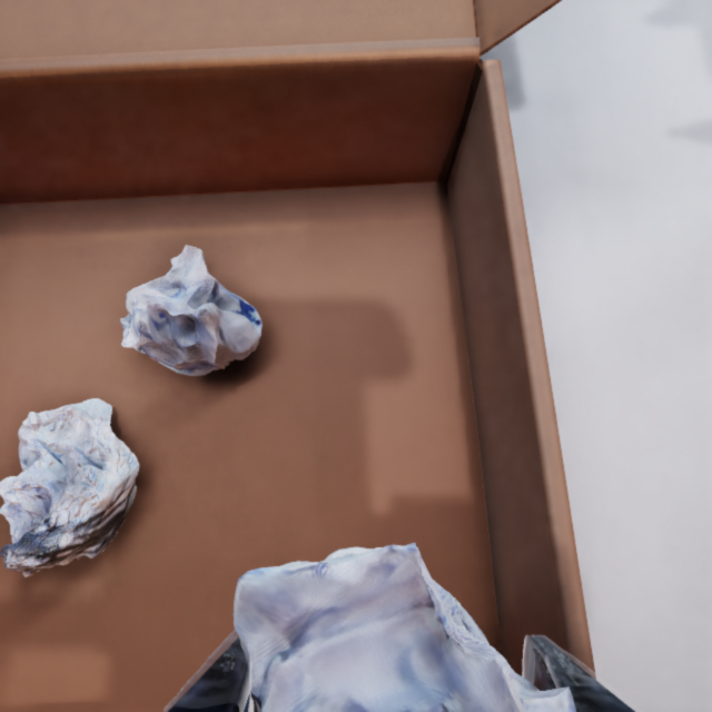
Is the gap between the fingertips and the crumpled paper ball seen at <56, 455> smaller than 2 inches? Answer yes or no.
No
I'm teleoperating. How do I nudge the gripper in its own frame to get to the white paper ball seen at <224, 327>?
Left: 1.9 inches, up: 1.4 inches, forward: 4.1 inches
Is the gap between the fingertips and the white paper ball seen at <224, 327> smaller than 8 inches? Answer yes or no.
Yes
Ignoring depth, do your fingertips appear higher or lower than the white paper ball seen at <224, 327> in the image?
Lower
